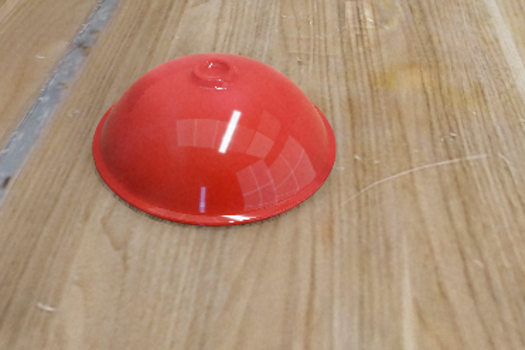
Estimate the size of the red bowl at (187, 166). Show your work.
Physical size ≈ 12.8 cm
Opposite edges: (141, 75), (280, 213)
Apparent size = √((280 - 141)² + (213 - 75)²) = 196 px
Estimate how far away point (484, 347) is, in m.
0.30
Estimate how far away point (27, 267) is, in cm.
34.5
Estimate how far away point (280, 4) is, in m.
0.59
